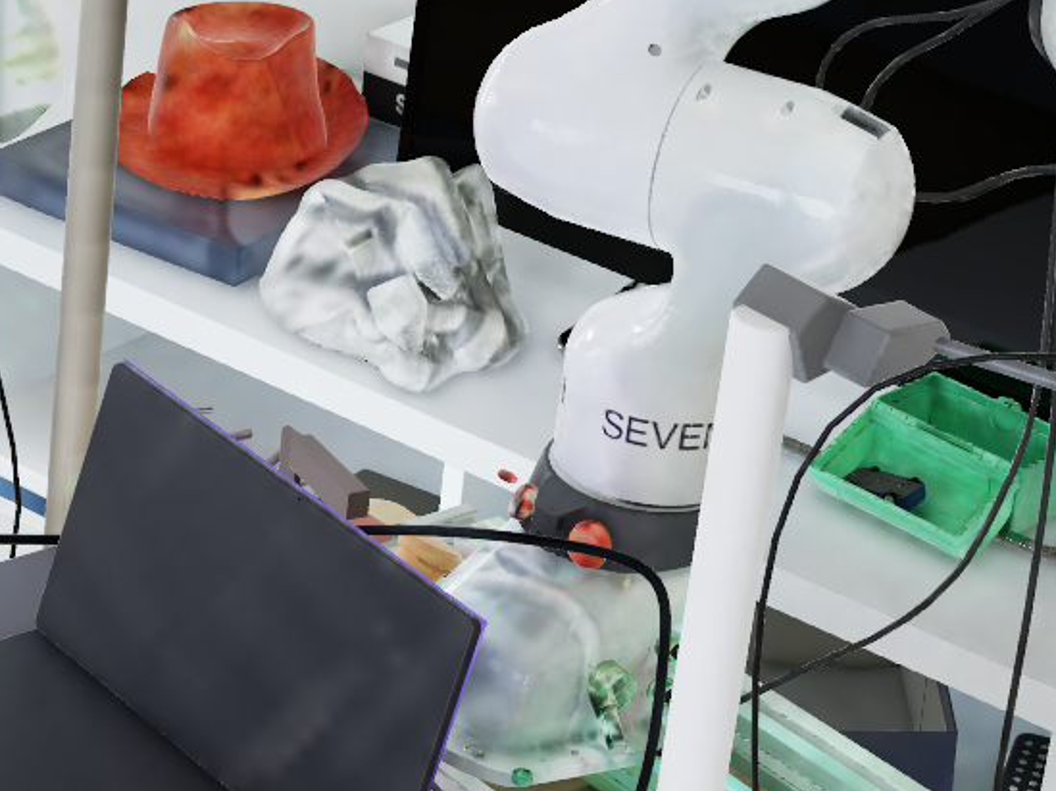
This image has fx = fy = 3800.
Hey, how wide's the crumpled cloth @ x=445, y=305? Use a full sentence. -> The estimated width of the crumpled cloth @ x=445, y=305 is 0.6 ft.
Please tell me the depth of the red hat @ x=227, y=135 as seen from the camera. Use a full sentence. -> Looking through the camera, the red hat @ x=227, y=135 is about 10.5 ft away.
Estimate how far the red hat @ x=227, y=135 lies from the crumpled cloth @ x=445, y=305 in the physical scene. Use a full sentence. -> The segment joining the crumpled cloth @ x=445, y=305 and the red hat @ x=227, y=135 has a length of 1.1 ft.
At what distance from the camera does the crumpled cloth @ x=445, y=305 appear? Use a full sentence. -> From the look of it, the crumpled cloth @ x=445, y=305 is 9.7 ft from the camera.
